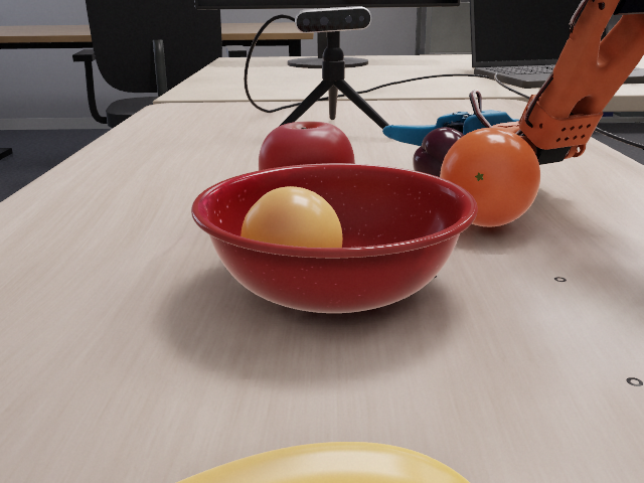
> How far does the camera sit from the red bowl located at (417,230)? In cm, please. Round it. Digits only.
42
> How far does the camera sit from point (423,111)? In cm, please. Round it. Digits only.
95
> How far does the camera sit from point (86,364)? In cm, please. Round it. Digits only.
31
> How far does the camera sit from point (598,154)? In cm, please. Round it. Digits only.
69
